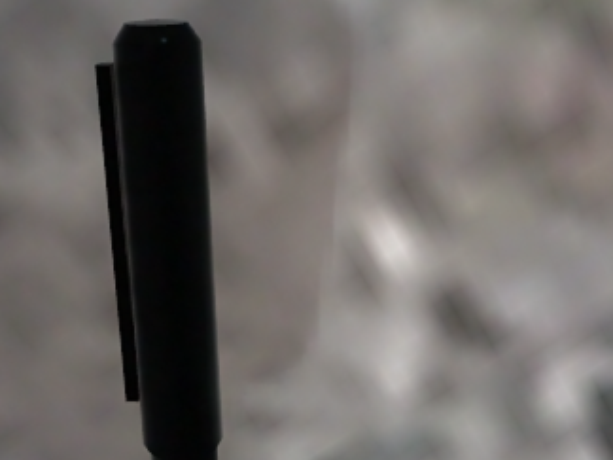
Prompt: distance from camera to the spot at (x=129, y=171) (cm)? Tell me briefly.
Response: About 8.1 cm.

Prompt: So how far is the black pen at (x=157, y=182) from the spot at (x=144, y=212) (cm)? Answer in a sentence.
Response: I get 0.3 cm.

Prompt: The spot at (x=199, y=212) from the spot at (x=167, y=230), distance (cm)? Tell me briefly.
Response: Somewhere around 0.4 cm.

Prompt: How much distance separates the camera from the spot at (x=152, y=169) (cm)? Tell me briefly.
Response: Estimated at 8.0 cm.

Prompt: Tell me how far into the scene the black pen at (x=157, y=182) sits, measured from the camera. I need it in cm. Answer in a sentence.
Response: The depth is 8.0 cm.

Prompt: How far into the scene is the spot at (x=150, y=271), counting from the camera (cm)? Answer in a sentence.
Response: That's 8.3 cm.

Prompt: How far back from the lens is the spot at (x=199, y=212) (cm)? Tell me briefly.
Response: 8.3 cm, roughly.

